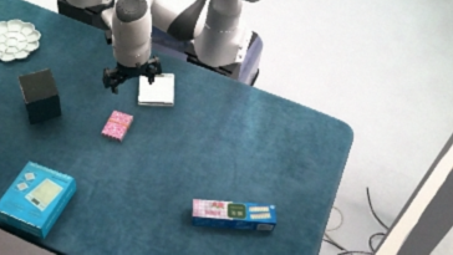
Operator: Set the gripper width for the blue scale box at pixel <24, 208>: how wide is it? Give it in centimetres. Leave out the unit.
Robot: 14
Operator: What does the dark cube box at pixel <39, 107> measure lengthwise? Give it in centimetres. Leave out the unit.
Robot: 14
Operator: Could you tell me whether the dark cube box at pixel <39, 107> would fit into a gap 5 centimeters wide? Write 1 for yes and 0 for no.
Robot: 0
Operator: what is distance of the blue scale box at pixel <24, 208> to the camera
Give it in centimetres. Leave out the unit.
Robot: 148
